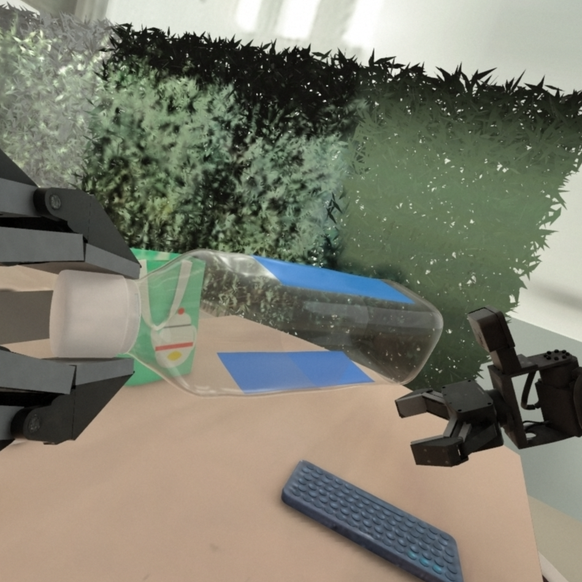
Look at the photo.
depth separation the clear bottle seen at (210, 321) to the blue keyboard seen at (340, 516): 0.432 m
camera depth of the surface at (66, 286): 0.127 m
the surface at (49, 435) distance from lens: 0.104 m
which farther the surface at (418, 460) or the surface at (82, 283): the surface at (418, 460)
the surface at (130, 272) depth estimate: 0.148 m
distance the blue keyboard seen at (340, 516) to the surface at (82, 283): 0.579 m
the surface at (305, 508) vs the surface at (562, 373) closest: the surface at (562, 373)
